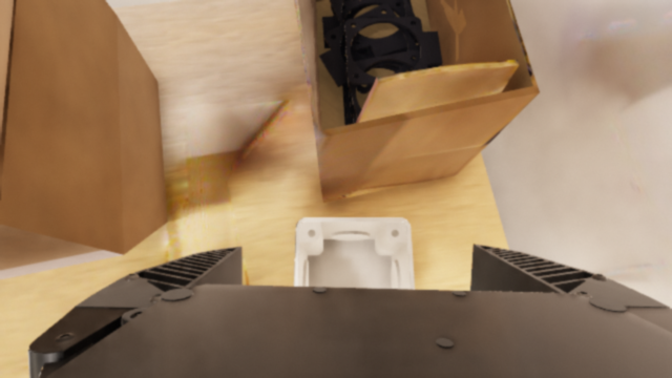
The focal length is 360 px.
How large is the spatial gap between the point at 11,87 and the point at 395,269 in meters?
0.18

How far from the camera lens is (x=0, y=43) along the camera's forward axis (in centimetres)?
10.7

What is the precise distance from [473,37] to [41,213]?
0.685 feet

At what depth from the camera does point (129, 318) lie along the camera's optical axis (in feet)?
0.26

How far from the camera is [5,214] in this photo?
10.3cm

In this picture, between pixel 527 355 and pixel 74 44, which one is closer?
pixel 527 355

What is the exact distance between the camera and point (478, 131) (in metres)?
0.17

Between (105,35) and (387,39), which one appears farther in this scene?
(387,39)

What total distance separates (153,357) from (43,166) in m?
0.12

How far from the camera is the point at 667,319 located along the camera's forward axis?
80 millimetres

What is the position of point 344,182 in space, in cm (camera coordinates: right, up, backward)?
(0.5, 0.4, -19.9)

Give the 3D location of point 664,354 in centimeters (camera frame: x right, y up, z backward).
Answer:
(4.1, -2.1, -4.4)

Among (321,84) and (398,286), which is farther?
(321,84)

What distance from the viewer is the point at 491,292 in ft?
0.21

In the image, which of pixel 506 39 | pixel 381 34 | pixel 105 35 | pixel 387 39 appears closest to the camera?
pixel 506 39

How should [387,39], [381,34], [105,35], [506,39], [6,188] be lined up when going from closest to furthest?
[6,188] < [506,39] < [105,35] < [387,39] < [381,34]

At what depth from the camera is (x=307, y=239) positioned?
172mm

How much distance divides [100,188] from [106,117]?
3.8 cm

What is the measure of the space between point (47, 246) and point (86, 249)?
0.047ft

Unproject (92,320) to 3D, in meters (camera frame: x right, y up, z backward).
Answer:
(-0.054, -0.029, -0.080)

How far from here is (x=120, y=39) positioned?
0.20 meters

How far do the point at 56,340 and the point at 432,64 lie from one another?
22.6 centimetres

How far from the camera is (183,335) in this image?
4.6cm
